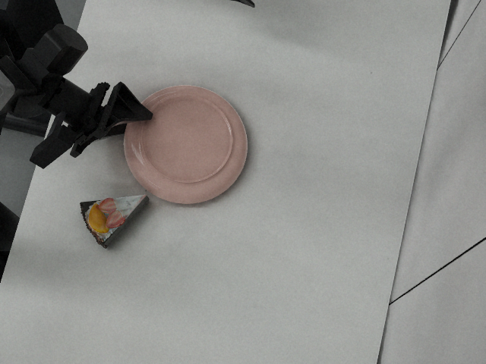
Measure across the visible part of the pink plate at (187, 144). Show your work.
Actual size ≈ 19.4 cm
Edge pixels: (153, 194), (219, 95)
Size in pixels = sqrt((219 - 153)^2 + (194 - 95)^2) = 119 px
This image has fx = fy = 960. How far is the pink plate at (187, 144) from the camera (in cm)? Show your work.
Depth = focal length * actual size / size in pixels = 960 * 19.4 / 119 = 156.5 cm
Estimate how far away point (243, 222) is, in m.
1.52
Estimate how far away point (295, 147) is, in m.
1.56
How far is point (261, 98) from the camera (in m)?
1.57
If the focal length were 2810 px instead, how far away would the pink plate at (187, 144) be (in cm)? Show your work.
Depth = focal length * actual size / size in pixels = 2810 * 19.4 / 119 = 458.1 cm
